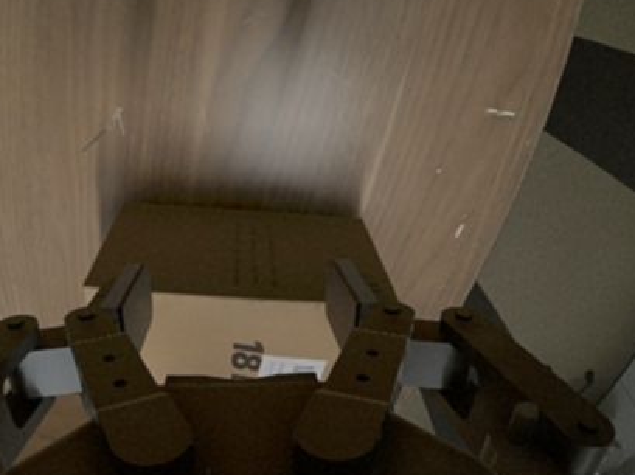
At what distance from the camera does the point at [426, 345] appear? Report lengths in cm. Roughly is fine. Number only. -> 11
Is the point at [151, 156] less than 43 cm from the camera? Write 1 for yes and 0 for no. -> 1
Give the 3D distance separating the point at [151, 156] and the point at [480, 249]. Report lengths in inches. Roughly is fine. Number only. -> 9
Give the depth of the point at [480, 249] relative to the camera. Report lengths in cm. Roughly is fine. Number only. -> 32
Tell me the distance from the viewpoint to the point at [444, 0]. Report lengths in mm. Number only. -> 223
